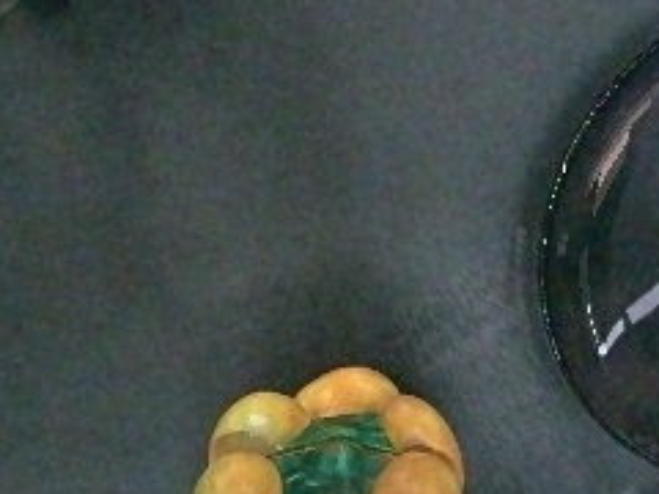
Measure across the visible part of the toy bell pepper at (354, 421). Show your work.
Physical size ≈ 4.3 cm
Opposite edges: (225, 412), (450, 429)
Size in pixels = √((450 − 225)² + (429 − 412)²) = 226 px
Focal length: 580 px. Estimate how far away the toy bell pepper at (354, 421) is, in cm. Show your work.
Distance = focal length × physical size ÷ size in pixels = 580 × 4.3 ÷ 226 = 11.0 cm
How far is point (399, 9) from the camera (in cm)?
12.0
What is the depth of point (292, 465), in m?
0.103
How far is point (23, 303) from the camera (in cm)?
13.1
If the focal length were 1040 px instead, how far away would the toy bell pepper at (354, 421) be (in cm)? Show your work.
Distance = focal length × physical size ÷ size in pixels = 1040 × 4.3 ÷ 226 = 19.8 cm
